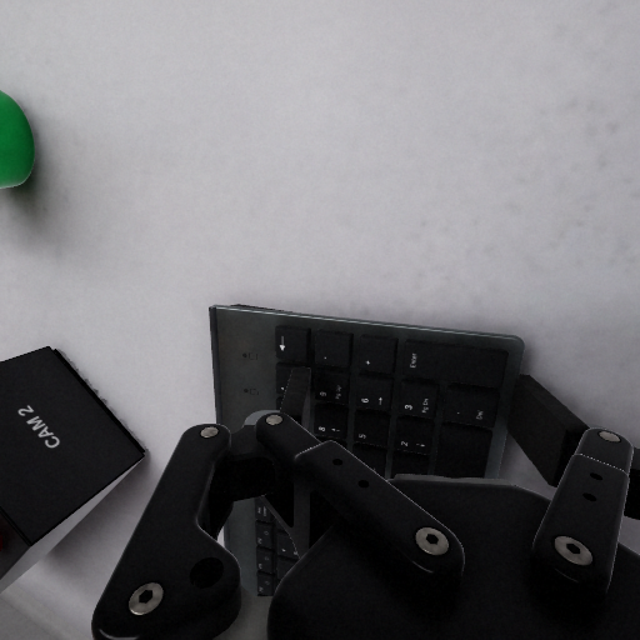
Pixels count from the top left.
Only counting the approach direction, point (165, 323) is forward of the fingertip plane by 2 in.
To be in line with point (296, 71), the fingertips should slide 2 in left.
Point (348, 236) is positioned to the gripper's left.
Horizontally, point (165, 323) is offset from the gripper to the left.
To point straight at point (348, 236), the robot's hand shifts in its camera picture up.
Pointing the TCP at point (165, 323) means moving it in the image up.
Viewed through the wrist-mounted camera, point (296, 71) is displaced vertically from the gripper's boresight by 5 in up.
In this image, the depth of point (296, 71) is roughly 6 in.
